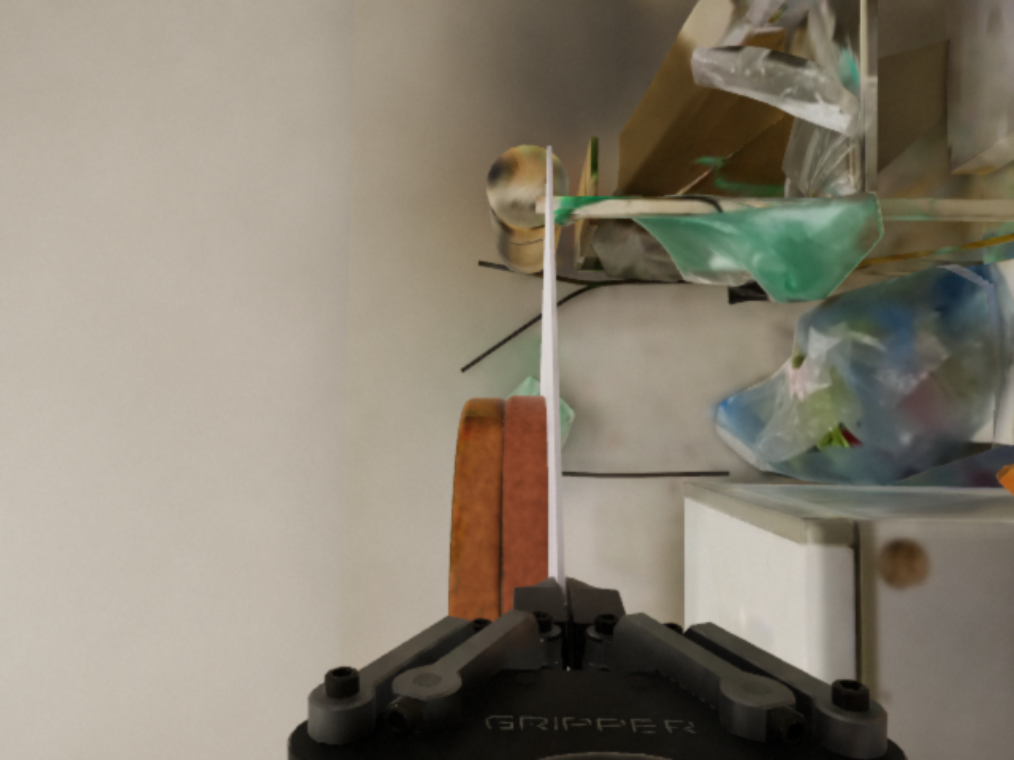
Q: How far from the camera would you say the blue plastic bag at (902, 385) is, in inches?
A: approx. 38.7 inches
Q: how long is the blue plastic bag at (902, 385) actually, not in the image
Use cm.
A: approx. 44.2 centimeters
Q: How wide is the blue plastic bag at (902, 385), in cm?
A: approx. 29.5 centimeters
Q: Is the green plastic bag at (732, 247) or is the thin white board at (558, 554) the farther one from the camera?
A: the green plastic bag
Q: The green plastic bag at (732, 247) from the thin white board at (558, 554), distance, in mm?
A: approx. 787 millimeters
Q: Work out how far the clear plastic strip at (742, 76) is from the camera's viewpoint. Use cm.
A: approx. 95.1 centimeters
